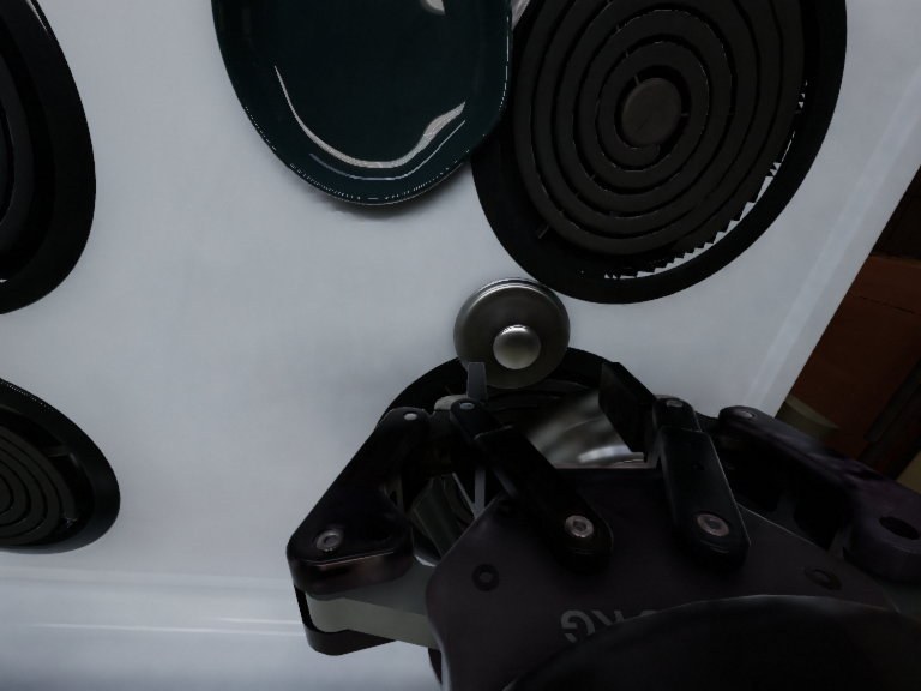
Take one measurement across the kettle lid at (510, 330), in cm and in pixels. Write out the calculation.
Physical size ≈ 7.2 cm
Endpoints: (466, 300), (558, 364)
Apparent size = sqrt((558 - 466)^2 + (364 - 300)^2) = 112 px
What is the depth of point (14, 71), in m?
0.19
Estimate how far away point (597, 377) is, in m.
0.26
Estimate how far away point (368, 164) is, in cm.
19.6
